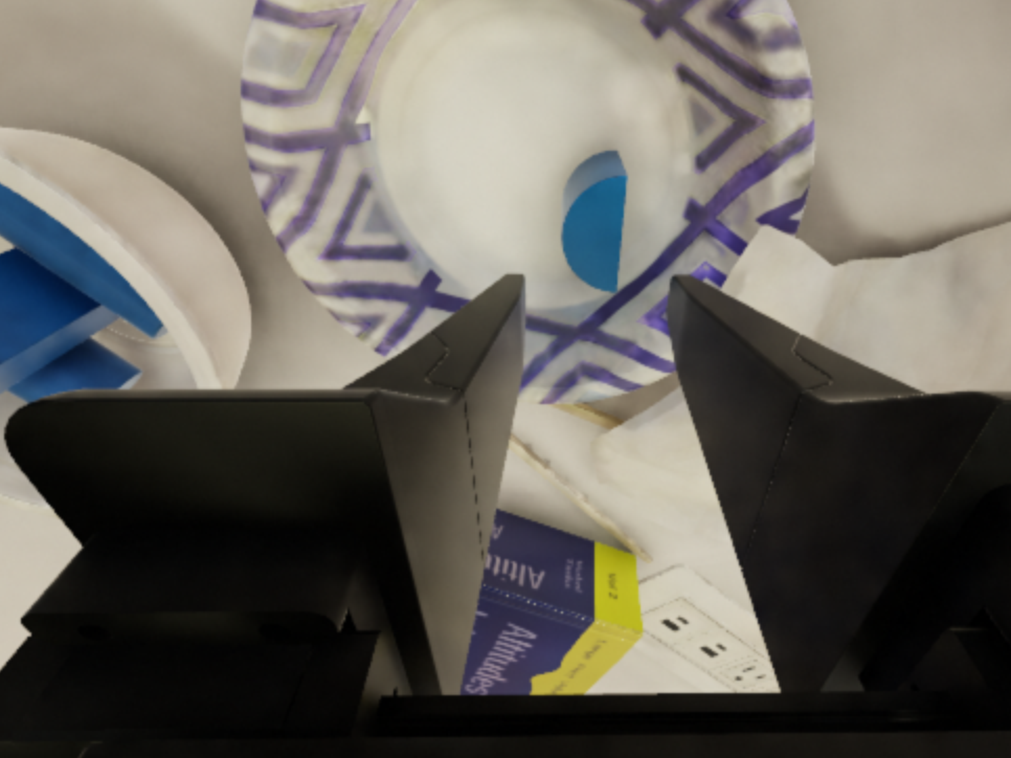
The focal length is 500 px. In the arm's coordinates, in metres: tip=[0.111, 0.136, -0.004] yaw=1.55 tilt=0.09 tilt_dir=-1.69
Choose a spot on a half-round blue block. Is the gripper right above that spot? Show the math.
Half-round blue block: pixel (597, 239)
Where the gripper would land: (598, 234)
Offset right in the image: about -0.001 m
Offset up in the image: about -0.002 m
Image right, in the arm's axes = (cos(yaw), sin(yaw)) = (cos(1.55), sin(1.55)) = (0.021, 1.000)
Image up, in the arm's axes = (-sin(yaw), cos(yaw)) = (-1.000, 0.021)
Move = offset right * image right + offset up * image up = -0.001 * (0.021, 1.000) + (-0.002) * (-1.000, 0.021) = (0.002, -0.001) m
Goal = tip + move = (0.111, 0.136) + (0.002, -0.001) = (0.113, 0.135) m
Length of the move = sqrt(0.002^2 + (-0.001)^2) = 0.002 m
Lined up (within 0.02 m)? 0.002 < 0.02, so yes
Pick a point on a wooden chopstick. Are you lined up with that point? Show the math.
Wooden chopstick: pixel (518, 444)
Where the gripper would land: (598, 234)
Offset right in the image: about -0.032 m
Offset up in the image: about -0.117 m
Image right, in the arm's axes = (cos(yaw), sin(yaw)) = (cos(1.55), sin(1.55)) = (0.021, 1.000)
Image up, in the arm's axes = (-sin(yaw), cos(yaw)) = (-1.000, 0.021)
Move = offset right * image right + offset up * image up = -0.032 * (0.021, 1.000) + (-0.117) * (-1.000, 0.021) = (0.116, -0.034) m
Goal = tip + move = (0.111, 0.136) + (0.116, -0.034) = (0.227, 0.102) m
Length of the move = sqrt(0.116^2 + (-0.034)^2) = 0.121 m
Lined up (within 0.02 m)? 0.121 >= 0.02, so no
